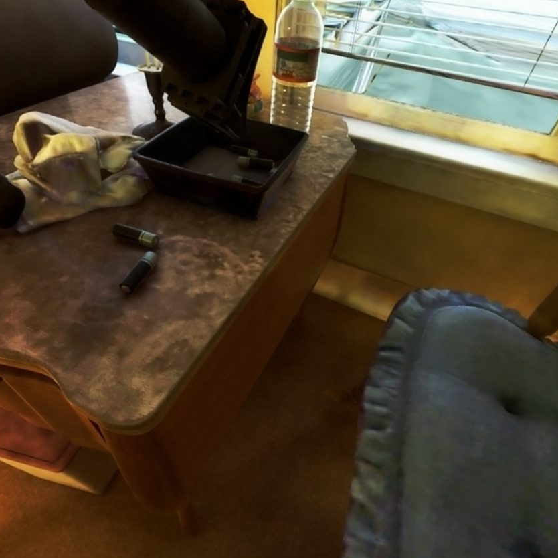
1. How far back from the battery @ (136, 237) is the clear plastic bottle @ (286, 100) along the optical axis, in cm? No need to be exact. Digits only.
15
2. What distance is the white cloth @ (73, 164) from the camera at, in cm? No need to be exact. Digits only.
37
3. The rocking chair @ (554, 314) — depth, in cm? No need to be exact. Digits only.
43
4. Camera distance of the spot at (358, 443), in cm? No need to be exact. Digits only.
36
